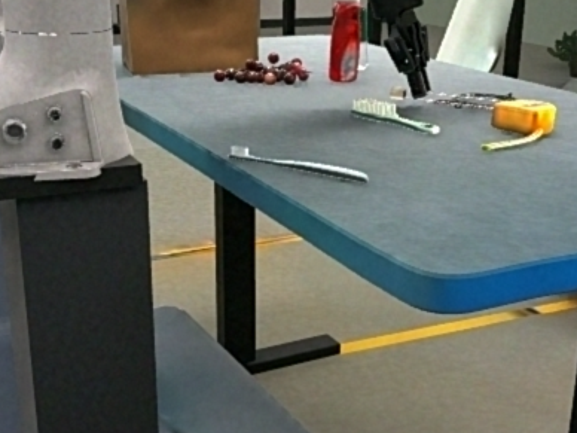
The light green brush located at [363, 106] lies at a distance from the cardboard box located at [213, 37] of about 1.5 feet.
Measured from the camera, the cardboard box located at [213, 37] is 5.4 feet away.
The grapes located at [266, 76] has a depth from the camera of 5.1 feet.
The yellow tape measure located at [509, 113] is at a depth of 4.1 feet.
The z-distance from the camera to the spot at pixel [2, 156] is 3.1 feet.
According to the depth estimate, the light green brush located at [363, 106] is 4.3 feet from the camera.
